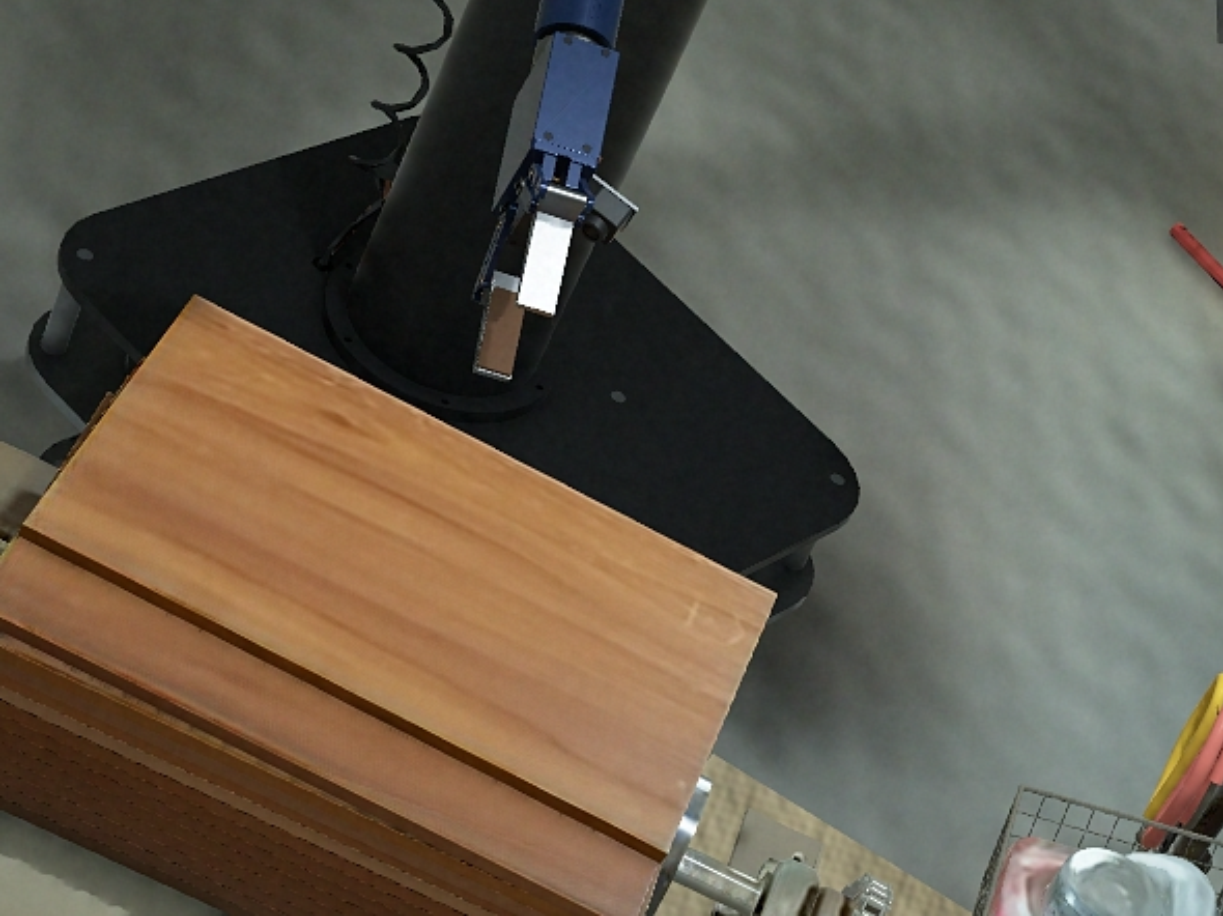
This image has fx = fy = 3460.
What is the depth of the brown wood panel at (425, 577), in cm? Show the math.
Physical size ≈ 36.7 cm
Endpoints: (105, 414), (721, 728)
Apparent size = √((721 − 105)² + (728 − 414)²) = 691 px
Distance = focal length × physical size ÷ apparent size = 3460 × 36.7 ÷ 691 = 183.8 cm
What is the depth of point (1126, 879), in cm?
189.2
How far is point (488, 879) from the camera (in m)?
1.731
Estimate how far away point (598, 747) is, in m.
1.800
